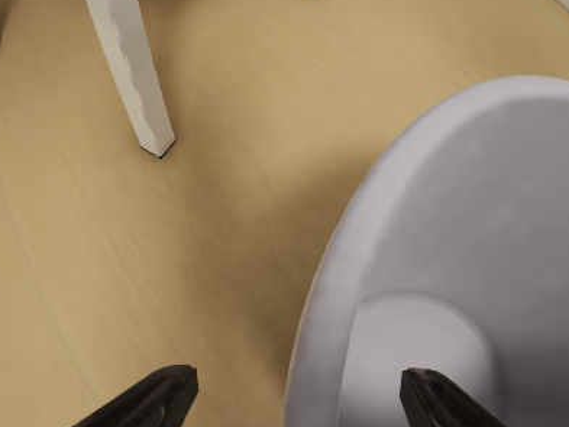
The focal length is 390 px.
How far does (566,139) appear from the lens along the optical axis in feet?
0.42

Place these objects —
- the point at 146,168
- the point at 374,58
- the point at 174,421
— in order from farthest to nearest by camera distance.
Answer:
the point at 374,58
the point at 146,168
the point at 174,421

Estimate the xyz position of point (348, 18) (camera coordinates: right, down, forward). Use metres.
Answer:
(0.085, -0.268, 0.476)

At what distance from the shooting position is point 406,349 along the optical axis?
29.3 centimetres

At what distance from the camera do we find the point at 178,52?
42.3cm

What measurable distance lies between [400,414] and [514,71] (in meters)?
0.49

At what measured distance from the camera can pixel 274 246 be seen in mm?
327

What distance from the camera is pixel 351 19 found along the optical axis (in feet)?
1.56

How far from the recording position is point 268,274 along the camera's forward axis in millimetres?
316

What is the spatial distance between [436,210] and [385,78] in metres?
0.31

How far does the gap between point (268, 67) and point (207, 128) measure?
109 mm

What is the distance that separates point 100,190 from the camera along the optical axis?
0.34 meters

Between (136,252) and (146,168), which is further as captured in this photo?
(146,168)

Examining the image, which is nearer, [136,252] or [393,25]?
[136,252]

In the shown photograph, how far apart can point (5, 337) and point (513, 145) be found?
39.3 centimetres

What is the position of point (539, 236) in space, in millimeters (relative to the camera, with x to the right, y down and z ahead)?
(150, 13, 192)

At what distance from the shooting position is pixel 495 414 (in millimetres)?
266

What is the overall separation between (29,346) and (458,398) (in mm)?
334

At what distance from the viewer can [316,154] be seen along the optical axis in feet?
1.22

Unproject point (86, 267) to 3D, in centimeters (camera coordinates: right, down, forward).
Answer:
(-17.4, 4.6, 30.6)

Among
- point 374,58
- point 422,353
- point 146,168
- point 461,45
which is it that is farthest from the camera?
point 461,45

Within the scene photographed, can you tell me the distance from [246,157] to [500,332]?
0.912 ft

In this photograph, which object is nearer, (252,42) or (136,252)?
(136,252)
